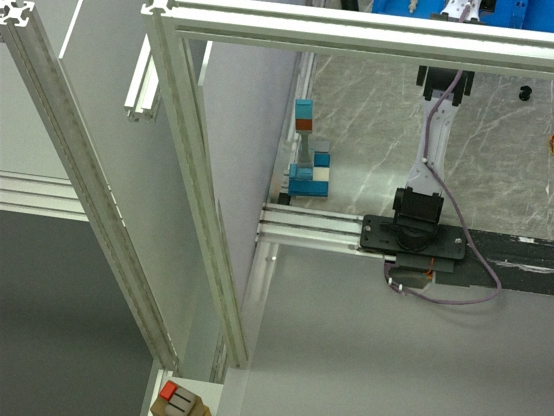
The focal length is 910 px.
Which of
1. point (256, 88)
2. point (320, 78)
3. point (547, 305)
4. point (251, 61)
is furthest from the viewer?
point (320, 78)

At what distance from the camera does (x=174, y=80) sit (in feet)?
3.041

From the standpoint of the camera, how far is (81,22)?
3.225 feet

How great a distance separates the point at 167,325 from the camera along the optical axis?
1.585 m

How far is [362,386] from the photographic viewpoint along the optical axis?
164.2 cm

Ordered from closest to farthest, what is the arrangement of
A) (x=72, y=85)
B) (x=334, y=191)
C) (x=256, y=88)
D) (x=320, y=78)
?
(x=72, y=85) → (x=256, y=88) → (x=334, y=191) → (x=320, y=78)

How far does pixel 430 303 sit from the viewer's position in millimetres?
1715

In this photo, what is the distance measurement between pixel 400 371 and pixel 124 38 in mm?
832

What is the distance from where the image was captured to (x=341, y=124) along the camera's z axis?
1925 mm

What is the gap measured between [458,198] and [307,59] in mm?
490

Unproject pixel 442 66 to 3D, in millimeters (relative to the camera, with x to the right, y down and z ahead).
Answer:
(149, -127, 818)

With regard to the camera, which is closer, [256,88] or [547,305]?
[256,88]

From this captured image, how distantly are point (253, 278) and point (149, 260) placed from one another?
1.260ft

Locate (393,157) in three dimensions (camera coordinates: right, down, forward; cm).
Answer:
(23.9, -10.3, 188.0)

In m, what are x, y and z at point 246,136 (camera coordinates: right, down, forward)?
(-0.046, -0.109, 1.394)

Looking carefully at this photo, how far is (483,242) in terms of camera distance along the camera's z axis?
1.774 m

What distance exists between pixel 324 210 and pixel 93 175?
78.7 centimetres

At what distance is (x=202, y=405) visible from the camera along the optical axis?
1.533m

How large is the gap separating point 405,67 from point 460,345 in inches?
25.41

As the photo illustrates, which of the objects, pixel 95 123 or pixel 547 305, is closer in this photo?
pixel 95 123

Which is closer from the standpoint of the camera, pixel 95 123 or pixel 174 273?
pixel 95 123

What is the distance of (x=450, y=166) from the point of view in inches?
73.43

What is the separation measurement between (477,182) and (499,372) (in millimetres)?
399
